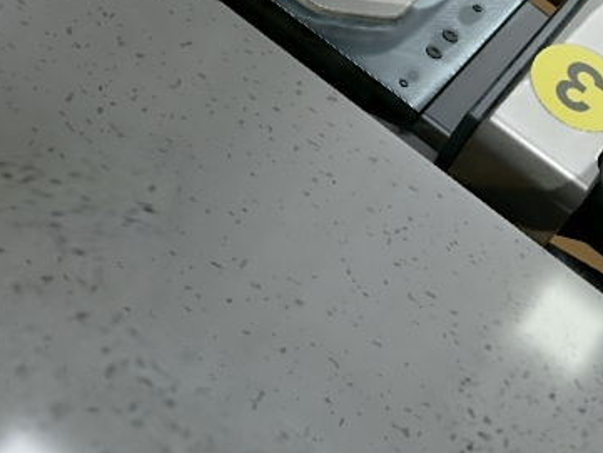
In the actual world, the spot at (202, 259) is how far from the spot at (114, 348)? Round it.
Answer: 2 inches
In the actual world, the spot at (560, 395) is how far from the spot at (301, 77)?
(A) 11 inches
(B) 6 inches
(C) 4 inches
(D) 17 inches
Answer: B
In the actual world, the spot at (55, 353) is how far from the spot at (37, 285)? Round it.
Answer: 1 inch
Which sits further from the lens, the spot at (301, 77) or the spot at (55, 353)?
(A) the spot at (55, 353)
(B) the spot at (301, 77)
Answer: B
Would you say the spot at (4, 22) or the spot at (114, 348) is farther from the camera?
(A) the spot at (114, 348)
(B) the spot at (4, 22)
Answer: B
From this vantage point, how far off is the spot at (560, 395)?
(A) 30 inches
(B) 12 inches
(C) 19 inches
(D) 7 inches
Answer: C
So how far away from us is the spot at (202, 259) in this picture?
(A) 26 inches
(B) 18 inches
(C) 39 inches
Answer: B
